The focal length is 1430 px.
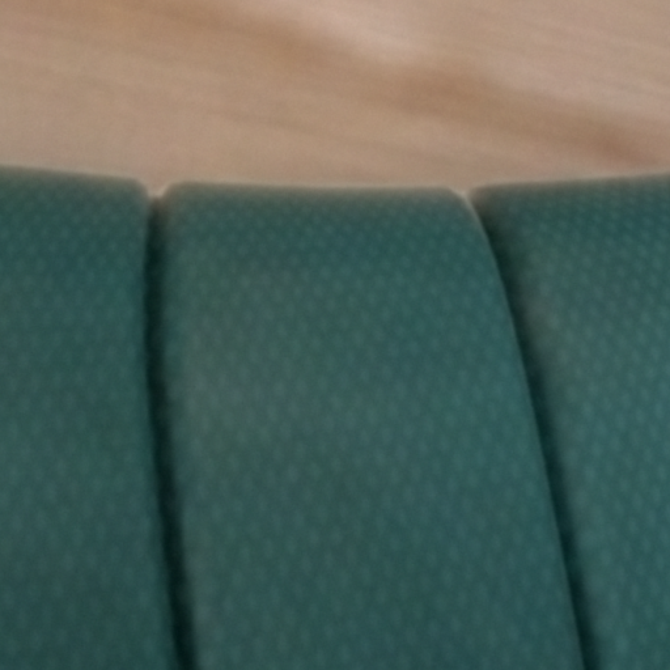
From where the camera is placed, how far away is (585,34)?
0.654 ft

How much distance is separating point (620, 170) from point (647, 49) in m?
0.019

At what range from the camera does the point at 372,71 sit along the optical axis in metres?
0.187

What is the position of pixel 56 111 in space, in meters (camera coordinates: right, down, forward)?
(-0.034, -0.027, 0.171)

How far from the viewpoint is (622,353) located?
91mm

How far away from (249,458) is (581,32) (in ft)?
0.437

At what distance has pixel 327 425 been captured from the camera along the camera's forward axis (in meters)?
0.084

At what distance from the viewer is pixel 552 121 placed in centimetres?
19.5

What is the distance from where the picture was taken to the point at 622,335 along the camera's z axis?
0.091 metres

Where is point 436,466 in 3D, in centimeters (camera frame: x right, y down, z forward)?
(0.6, 0.8, 8.4)

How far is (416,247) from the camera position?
93 mm

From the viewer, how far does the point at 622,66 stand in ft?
0.657

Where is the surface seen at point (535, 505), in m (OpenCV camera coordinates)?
(0.012, 0.010, 0.085)

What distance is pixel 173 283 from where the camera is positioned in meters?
0.087
